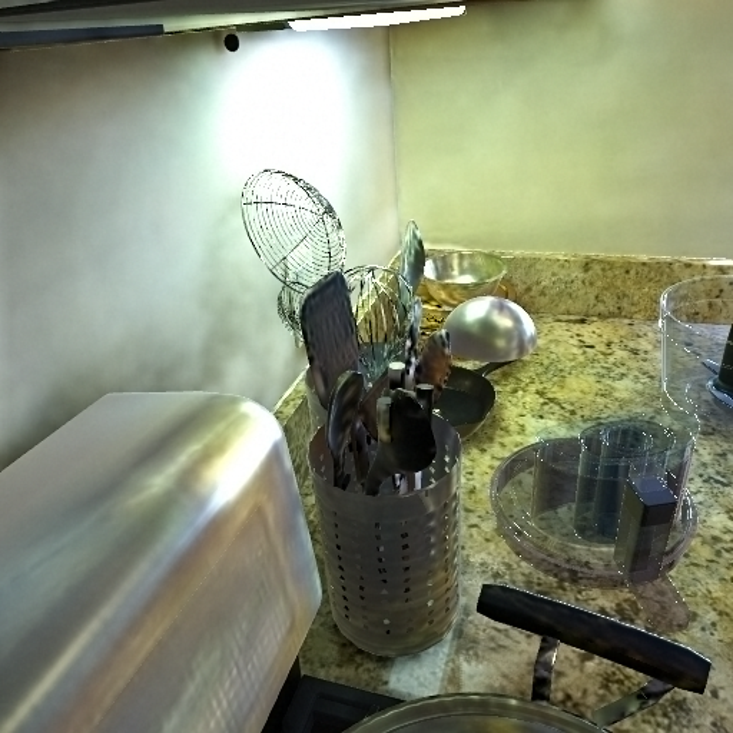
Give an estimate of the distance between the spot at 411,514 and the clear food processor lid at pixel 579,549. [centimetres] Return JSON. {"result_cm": 21.2}
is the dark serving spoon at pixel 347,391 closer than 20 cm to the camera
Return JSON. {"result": false}
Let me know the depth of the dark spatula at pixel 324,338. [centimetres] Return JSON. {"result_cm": 47.3}
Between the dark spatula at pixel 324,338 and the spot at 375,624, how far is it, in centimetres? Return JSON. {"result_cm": 23.8}
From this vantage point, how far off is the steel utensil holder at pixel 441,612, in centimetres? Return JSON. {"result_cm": 52.2}
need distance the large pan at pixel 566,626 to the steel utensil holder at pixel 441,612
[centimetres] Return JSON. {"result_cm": 14.7}
